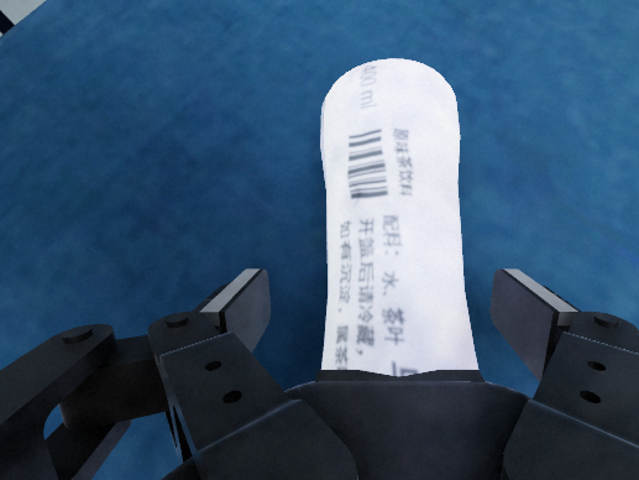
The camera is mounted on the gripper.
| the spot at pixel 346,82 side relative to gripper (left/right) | Left |
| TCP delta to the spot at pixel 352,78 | 1.1 centimeters left, 8.0 centimeters up, 2.1 centimeters forward |
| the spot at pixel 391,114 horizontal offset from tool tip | 0.4 centimeters right |
